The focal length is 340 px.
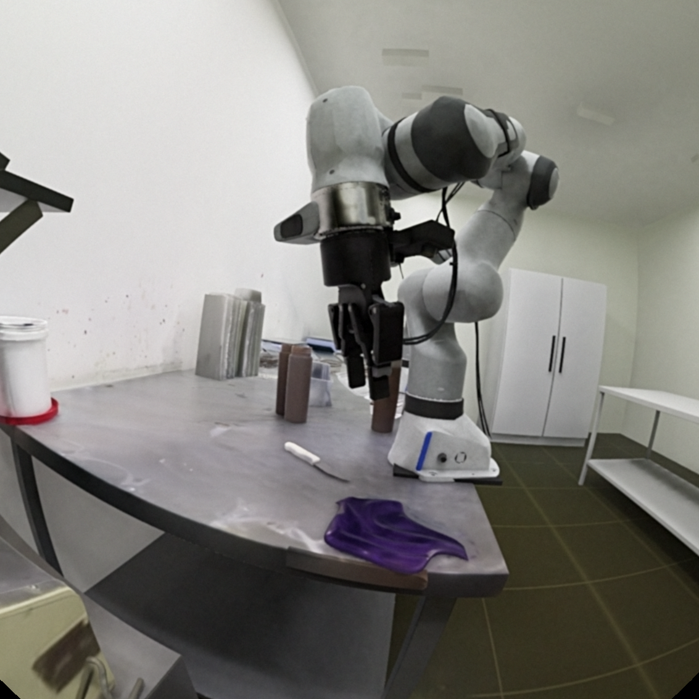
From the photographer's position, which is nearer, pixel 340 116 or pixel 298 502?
pixel 340 116

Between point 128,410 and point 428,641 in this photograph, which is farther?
point 128,410

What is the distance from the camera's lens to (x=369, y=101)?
301mm

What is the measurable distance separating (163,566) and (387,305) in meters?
1.215

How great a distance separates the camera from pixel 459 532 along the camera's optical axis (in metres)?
0.386

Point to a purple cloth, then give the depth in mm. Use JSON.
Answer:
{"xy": [368, 521], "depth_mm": 396}

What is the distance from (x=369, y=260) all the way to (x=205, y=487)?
1.257ft

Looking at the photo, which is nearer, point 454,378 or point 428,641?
point 428,641

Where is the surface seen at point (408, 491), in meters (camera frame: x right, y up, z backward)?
(0.095, -0.230, -0.507)

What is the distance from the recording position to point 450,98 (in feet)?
0.887

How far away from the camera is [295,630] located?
0.752 m

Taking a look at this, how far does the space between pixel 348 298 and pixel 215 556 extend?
1179 mm

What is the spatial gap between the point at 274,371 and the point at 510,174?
1293mm

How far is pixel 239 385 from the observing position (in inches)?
44.93

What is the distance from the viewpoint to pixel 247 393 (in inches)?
41.36

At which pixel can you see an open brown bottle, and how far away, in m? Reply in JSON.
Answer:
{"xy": [294, 412], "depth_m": 0.800}

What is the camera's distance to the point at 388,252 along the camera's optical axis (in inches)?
13.46

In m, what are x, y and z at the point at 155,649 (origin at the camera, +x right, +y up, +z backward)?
(-0.270, -0.430, -0.285)

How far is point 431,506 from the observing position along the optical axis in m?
0.458
